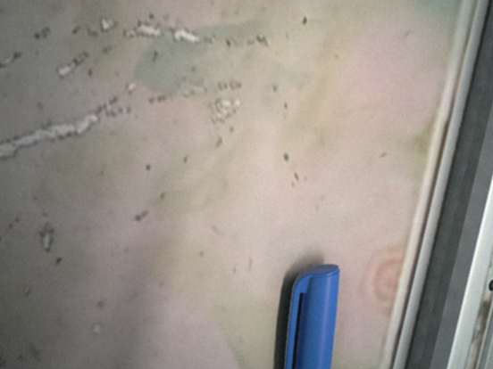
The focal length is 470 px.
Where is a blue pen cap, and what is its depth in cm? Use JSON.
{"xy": [321, 318], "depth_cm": 16.9}
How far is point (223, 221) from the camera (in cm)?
16.9
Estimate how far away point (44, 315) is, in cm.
15.4
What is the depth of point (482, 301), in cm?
20.8
